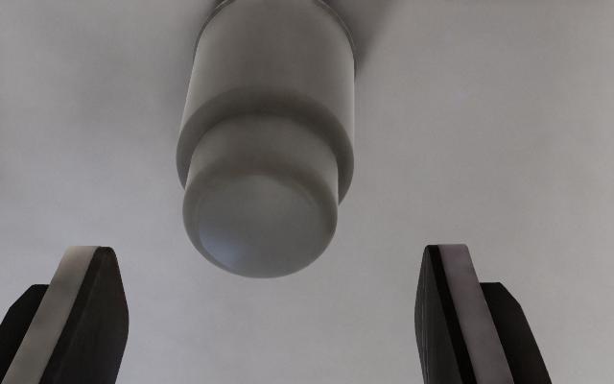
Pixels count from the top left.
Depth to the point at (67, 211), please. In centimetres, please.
20.5 centimetres.
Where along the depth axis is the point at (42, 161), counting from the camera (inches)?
7.6 inches.
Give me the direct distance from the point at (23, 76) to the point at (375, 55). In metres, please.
0.099 metres.
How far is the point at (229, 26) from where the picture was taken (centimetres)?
14.9 centimetres.
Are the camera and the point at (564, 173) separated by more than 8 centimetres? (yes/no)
Yes.
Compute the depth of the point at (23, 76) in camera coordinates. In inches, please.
7.0 inches.
